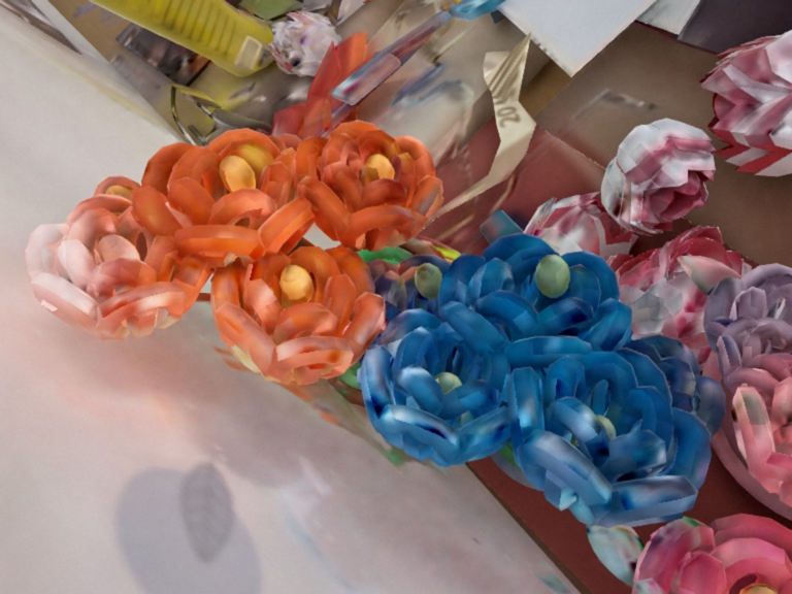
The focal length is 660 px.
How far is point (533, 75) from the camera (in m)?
0.365
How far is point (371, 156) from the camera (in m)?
0.174
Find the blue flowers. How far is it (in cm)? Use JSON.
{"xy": [542, 390], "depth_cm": 15.4}
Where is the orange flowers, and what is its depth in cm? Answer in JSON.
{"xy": [258, 227], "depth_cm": 16.9}
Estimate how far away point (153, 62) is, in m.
0.627
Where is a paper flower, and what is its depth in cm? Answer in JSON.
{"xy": [657, 157], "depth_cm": 23.2}
